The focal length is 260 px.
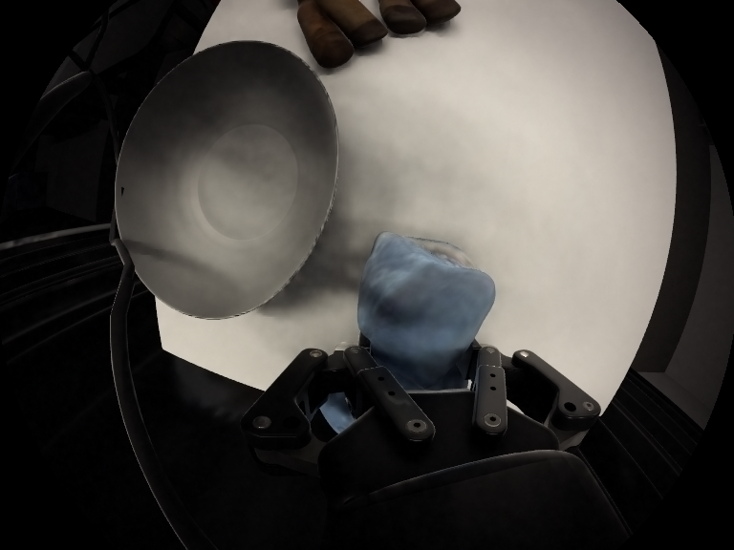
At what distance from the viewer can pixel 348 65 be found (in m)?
0.15

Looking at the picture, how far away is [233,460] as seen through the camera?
0.27 meters

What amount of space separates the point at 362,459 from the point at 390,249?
0.10 m

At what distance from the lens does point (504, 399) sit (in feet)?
0.25

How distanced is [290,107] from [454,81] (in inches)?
4.88

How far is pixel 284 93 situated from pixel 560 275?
0.857ft

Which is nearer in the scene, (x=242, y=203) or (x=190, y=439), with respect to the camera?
(x=242, y=203)

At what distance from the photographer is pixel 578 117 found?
0.473ft

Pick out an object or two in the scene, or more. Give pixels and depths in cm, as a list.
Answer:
- grey bowl (224, 134): 16.0 cm

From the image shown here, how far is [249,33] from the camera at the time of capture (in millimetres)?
139

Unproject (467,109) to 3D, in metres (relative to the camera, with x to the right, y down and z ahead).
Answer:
(0.076, -0.124, 0.154)

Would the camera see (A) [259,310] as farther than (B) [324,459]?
Yes

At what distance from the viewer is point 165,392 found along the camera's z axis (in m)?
0.34

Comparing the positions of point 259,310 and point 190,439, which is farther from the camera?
point 190,439

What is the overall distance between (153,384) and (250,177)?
17.93 inches

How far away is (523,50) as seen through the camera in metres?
0.13

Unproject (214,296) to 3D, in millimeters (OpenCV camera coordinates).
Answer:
(-104, 15, 153)

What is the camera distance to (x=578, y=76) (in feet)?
0.43
